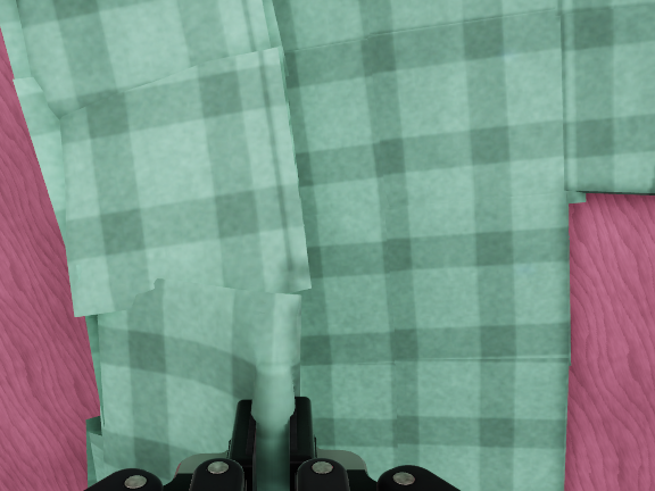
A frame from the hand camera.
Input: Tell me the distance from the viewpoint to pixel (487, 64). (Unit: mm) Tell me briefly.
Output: About 261mm from the camera.
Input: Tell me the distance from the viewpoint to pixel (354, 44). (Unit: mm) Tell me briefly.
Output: About 265mm from the camera.
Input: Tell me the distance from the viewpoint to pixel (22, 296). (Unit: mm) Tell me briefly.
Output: About 316mm from the camera.
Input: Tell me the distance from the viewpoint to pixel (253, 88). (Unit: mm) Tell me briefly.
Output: About 223mm from the camera.
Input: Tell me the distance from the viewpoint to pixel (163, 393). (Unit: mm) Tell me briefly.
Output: About 229mm from the camera.
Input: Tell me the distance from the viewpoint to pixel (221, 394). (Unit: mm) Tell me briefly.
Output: About 215mm from the camera.
